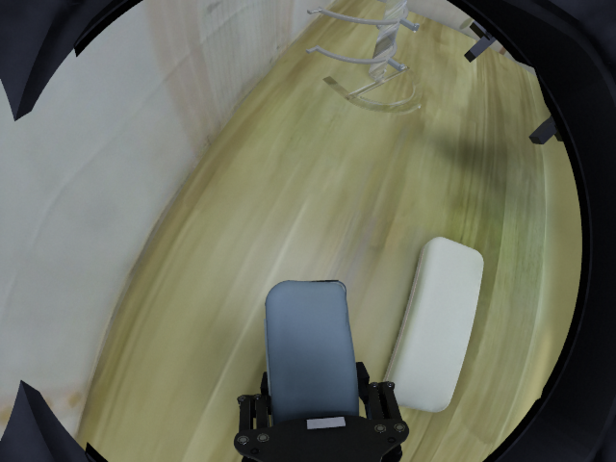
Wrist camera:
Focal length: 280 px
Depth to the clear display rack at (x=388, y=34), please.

10.3 in

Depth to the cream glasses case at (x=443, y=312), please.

8.5 in

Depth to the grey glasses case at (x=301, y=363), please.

6.0 in

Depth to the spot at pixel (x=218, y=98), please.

11.1 in

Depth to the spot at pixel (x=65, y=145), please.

5.1 in

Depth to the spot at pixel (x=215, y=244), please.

10.4 in

